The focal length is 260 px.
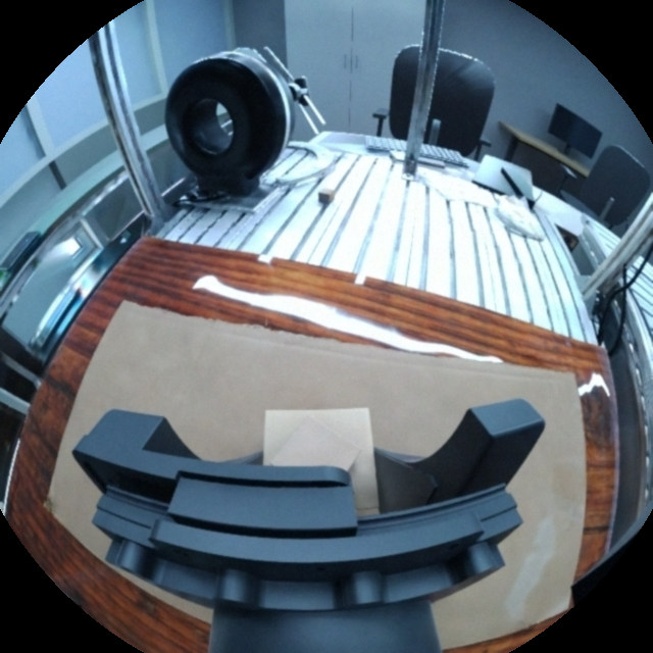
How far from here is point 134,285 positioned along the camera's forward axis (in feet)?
0.957

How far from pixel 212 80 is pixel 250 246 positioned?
0.263 meters

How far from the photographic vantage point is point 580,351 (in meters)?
0.231

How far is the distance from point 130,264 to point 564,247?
2.671ft

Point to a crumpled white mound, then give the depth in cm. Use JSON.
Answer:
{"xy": [514, 205], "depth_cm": 39.3}

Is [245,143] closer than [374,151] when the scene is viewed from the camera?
Yes

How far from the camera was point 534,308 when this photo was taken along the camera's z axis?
271 millimetres

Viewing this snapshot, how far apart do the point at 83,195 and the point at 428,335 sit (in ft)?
3.814

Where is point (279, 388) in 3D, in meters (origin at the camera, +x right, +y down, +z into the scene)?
(-0.040, 0.052, 0.211)

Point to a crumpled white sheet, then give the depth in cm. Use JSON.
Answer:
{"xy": [446, 189], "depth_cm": 42.2}

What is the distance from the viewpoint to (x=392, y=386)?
21.2 cm

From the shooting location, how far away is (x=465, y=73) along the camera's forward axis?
58.7 centimetres

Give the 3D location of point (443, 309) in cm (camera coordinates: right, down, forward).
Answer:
(13.0, -1.9, 26.6)

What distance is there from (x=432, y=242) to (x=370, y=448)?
0.302m

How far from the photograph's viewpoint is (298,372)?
0.220m

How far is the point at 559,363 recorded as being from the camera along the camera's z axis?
0.224 meters

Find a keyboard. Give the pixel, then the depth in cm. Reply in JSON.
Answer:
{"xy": [442, 155], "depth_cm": 53.7}

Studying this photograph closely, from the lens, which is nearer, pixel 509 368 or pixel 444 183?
pixel 509 368

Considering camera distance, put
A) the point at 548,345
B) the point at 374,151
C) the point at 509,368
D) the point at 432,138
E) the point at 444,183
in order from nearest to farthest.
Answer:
the point at 509,368, the point at 548,345, the point at 444,183, the point at 374,151, the point at 432,138

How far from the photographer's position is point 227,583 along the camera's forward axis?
0.074 feet
